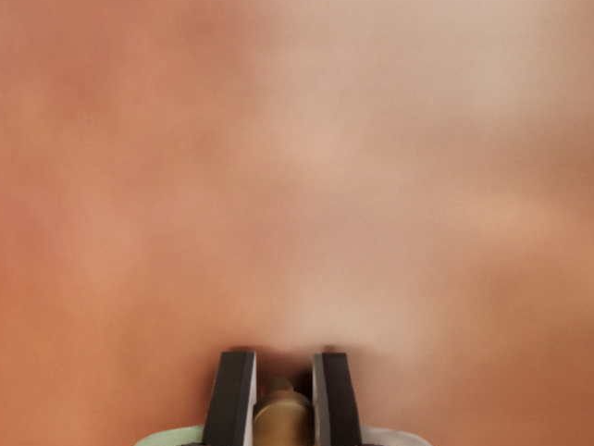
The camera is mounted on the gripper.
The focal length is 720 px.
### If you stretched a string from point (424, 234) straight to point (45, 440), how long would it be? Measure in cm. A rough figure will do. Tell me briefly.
Point (45, 440) lies at a distance from point (424, 234) of about 9cm.

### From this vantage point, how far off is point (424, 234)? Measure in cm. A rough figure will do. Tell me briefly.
In this image, the depth of point (424, 234) is roughly 15cm.

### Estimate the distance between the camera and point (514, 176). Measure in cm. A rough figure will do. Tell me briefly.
Measured from the camera, point (514, 176) is 15cm away.

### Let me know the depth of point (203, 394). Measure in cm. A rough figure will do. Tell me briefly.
Looking through the camera, point (203, 394) is about 15cm away.

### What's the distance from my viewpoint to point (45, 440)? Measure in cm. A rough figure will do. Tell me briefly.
Point (45, 440) is at a depth of 15cm.

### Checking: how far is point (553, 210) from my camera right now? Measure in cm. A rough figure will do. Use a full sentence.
The distance between the camera and point (553, 210) comes out to 15cm.

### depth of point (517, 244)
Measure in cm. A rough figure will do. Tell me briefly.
In this image, the depth of point (517, 244) is roughly 15cm.

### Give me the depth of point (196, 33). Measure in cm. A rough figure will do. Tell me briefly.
From the lens, point (196, 33) is about 13cm away.

